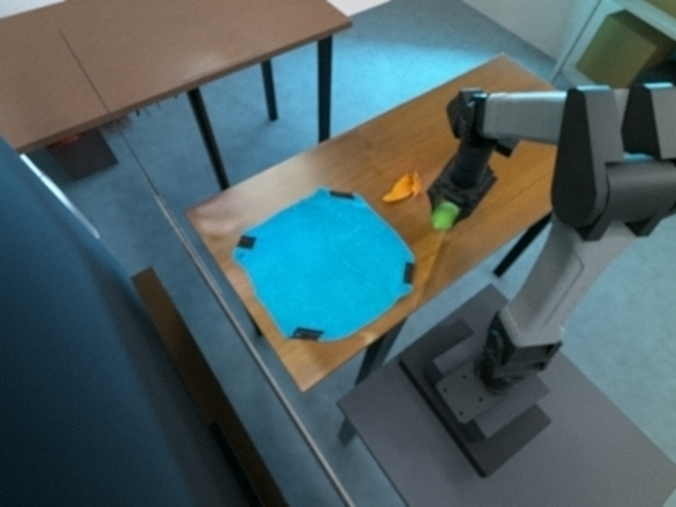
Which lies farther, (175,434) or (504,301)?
(504,301)

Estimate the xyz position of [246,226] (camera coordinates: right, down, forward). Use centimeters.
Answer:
(-19.6, -5.7, 82.8)

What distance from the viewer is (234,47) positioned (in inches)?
45.10

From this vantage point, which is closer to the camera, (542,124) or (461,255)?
(542,124)

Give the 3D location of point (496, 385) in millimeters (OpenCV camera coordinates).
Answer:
(243, 202, 593)

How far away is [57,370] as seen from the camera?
1.149ft

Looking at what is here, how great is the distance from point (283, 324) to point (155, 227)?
48.71 inches

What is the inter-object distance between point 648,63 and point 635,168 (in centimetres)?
222.1

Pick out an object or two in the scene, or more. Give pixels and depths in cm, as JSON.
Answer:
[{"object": "blue cloth", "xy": [361, 265], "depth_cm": 78.8}, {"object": "green lemon", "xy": [444, 214], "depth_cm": 76.0}]

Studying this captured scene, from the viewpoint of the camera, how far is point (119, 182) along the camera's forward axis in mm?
1823

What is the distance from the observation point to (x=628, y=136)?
0.368 metres

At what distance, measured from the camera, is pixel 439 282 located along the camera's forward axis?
77.7 centimetres

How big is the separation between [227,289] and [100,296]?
936mm

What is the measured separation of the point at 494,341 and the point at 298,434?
3.187 ft

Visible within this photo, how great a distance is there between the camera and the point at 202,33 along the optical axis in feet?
3.854

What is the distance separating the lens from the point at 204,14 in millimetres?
1227

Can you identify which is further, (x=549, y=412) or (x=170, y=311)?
(x=170, y=311)

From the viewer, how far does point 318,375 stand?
0.677 meters
